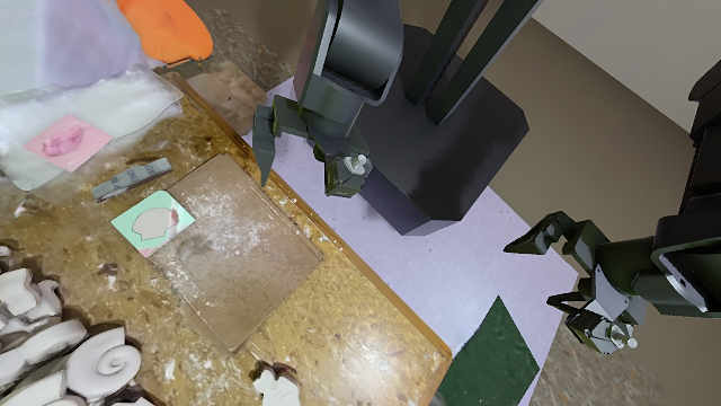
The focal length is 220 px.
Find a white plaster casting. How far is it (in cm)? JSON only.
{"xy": [16, 296], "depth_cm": 27.2}
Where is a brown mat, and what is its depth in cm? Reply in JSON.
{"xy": [247, 281], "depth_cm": 36.7}
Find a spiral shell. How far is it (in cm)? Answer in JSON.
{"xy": [89, 370], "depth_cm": 26.4}
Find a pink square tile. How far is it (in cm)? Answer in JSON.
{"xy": [52, 144], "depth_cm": 36.6}
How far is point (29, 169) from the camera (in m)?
0.355
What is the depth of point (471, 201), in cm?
61.5
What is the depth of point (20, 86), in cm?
37.8
